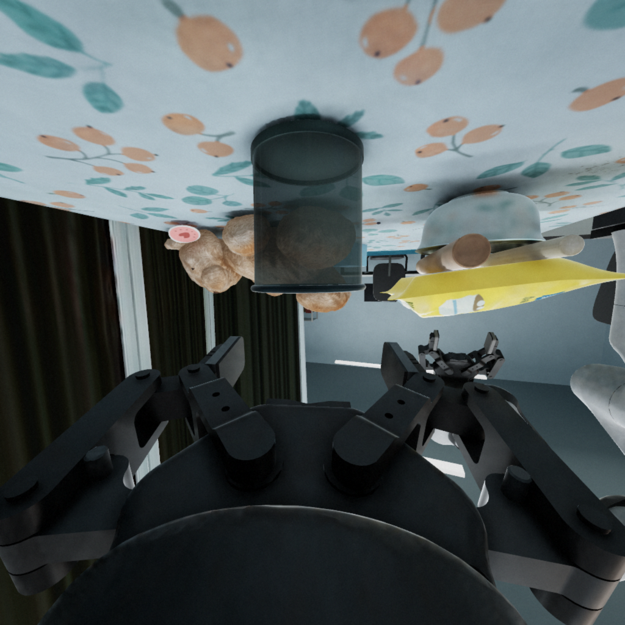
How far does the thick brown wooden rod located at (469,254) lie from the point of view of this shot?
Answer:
Around 19.4 cm.
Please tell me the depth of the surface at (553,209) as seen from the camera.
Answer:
Around 34.8 cm.
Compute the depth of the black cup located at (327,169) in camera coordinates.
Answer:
Estimated at 14.8 cm.
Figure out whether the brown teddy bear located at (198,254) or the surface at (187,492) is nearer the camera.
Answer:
The surface at (187,492) is nearer the lens.
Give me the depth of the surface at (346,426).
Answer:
I'd estimate 6.6 cm.
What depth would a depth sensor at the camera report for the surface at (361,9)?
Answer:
It's 8.7 cm away.
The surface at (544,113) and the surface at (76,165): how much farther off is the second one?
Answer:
Just about 5.6 cm.
